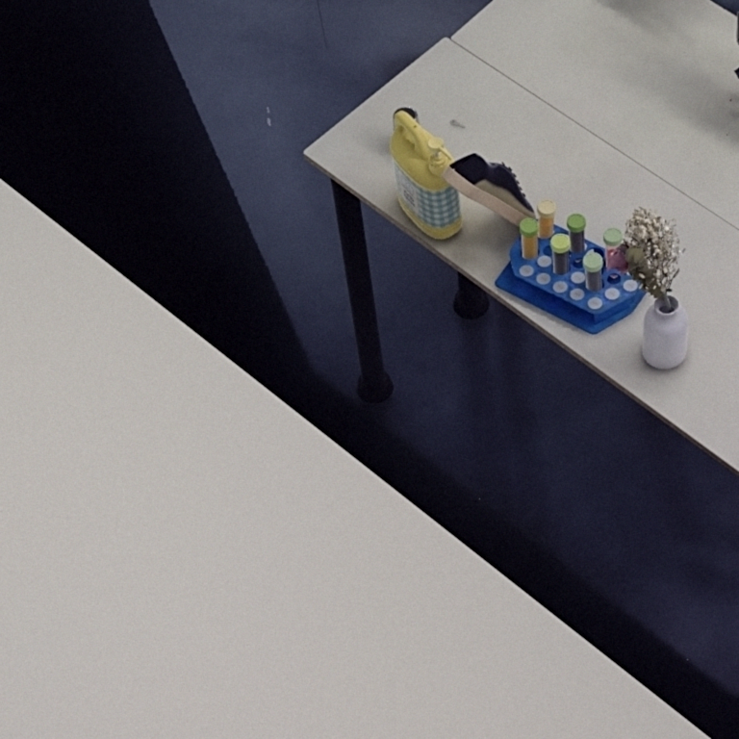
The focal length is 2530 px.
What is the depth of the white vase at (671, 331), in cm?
423.5
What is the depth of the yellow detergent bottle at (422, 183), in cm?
466.5
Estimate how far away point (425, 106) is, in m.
4.785
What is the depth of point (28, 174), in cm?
577.5
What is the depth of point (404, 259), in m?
5.533
